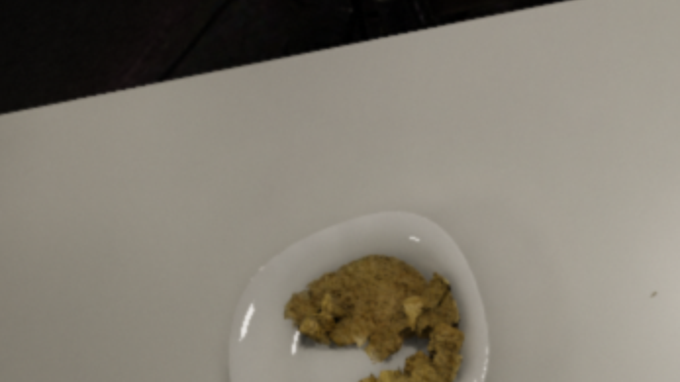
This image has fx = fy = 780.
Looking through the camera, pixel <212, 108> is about 0.869 meters away.
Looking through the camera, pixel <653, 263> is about 0.591 meters away.
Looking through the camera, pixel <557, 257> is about 0.624 meters away.
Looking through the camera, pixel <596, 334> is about 0.581 meters away.
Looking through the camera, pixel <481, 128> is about 0.718 meters away.
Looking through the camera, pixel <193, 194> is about 0.813 meters away.
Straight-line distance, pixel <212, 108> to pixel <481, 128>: 0.311 meters.
